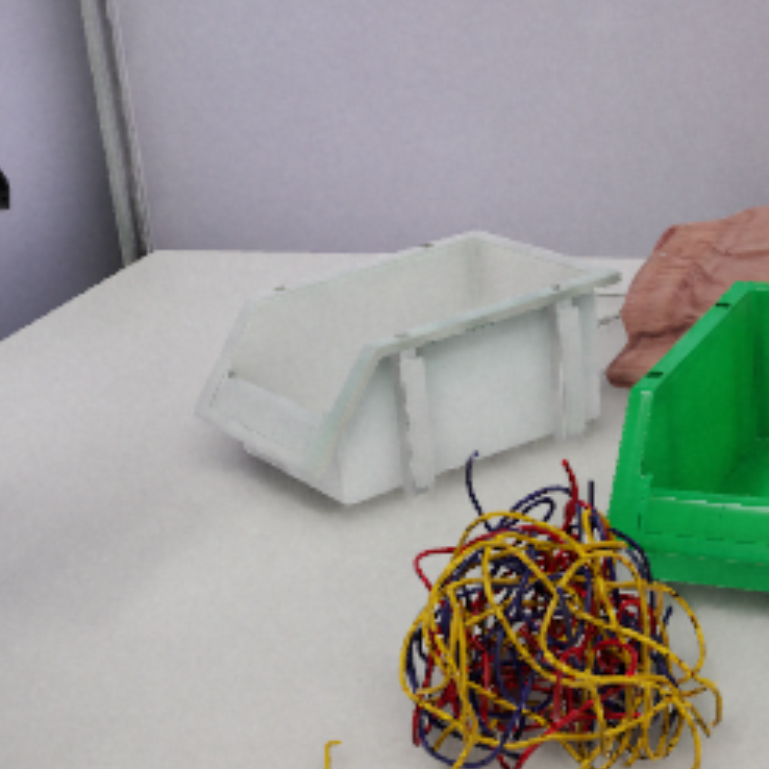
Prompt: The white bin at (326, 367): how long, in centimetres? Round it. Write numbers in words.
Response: nineteen centimetres

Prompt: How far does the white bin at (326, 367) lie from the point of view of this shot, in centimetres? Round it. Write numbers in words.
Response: ninety-eight centimetres

